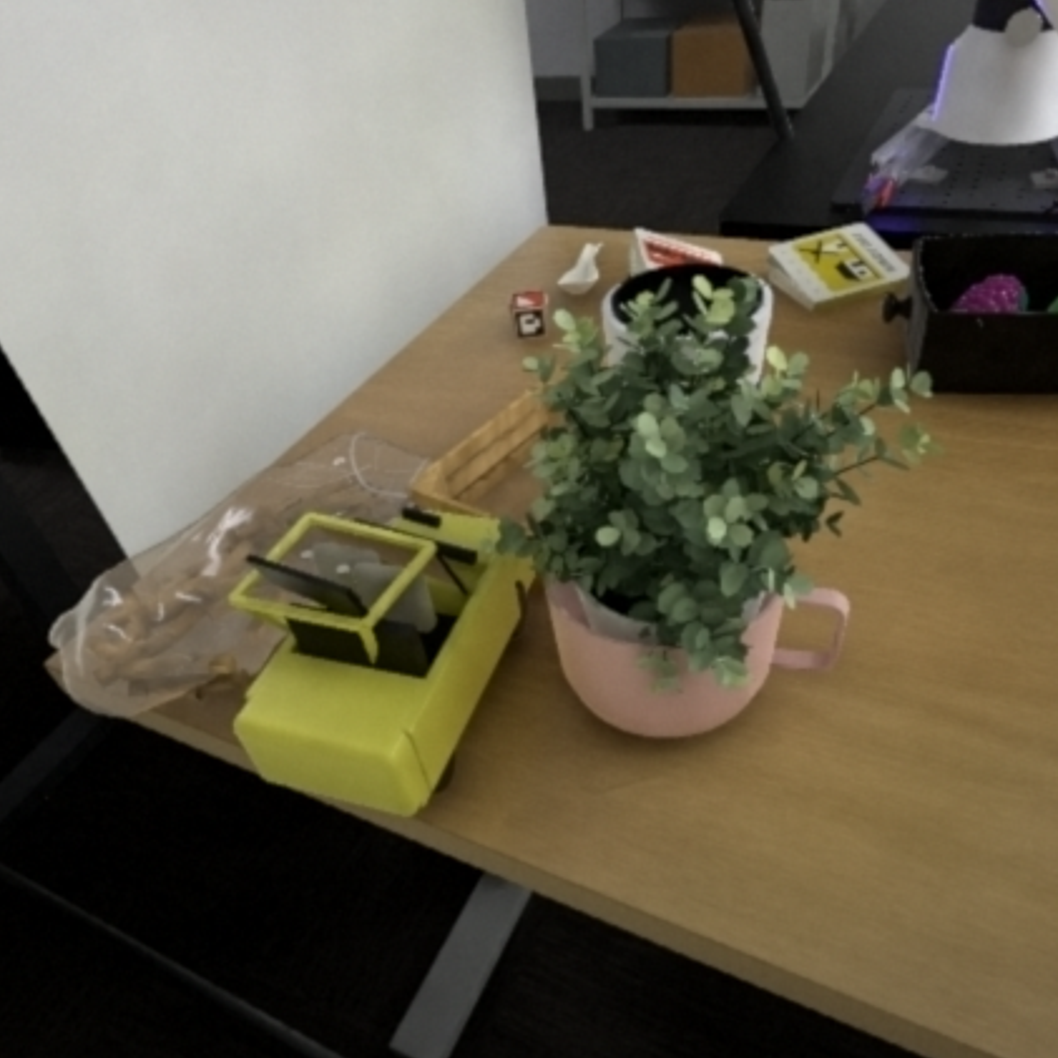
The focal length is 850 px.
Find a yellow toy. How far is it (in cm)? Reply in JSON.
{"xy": [388, 674], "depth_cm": 41.7}
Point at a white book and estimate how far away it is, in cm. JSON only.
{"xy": [858, 267], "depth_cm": 77.9}
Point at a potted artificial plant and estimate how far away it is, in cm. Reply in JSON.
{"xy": [642, 529], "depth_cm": 36.4}
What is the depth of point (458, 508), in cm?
53.6
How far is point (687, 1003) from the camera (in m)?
1.106
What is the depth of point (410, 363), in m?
0.784
